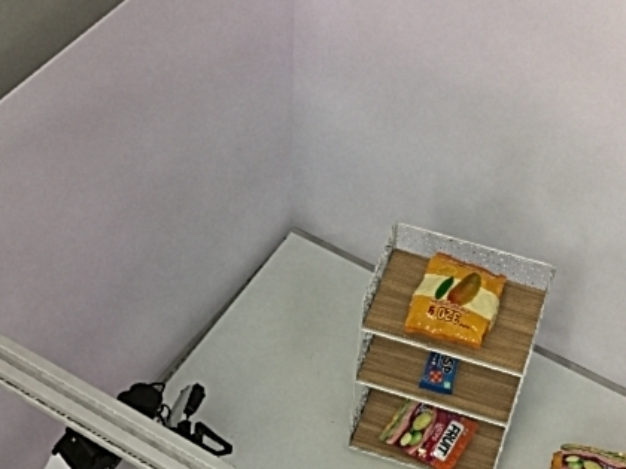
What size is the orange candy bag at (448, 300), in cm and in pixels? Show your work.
Physical size ≈ 14.7 cm
Edges: (416, 289), (496, 316)
Apparent size = √((496 - 416)² + (316 - 289)²) = 84 px
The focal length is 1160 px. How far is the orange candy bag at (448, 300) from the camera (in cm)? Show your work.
Depth = focal length × physical size / apparent size = 1160 × 14.7 / 84 = 203.0 cm
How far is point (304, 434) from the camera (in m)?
2.375
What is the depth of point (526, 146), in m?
2.152
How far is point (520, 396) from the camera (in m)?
2.461
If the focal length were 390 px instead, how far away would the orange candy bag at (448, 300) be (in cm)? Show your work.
Depth = focal length × physical size / apparent size = 390 × 14.7 / 84 = 68.2 cm
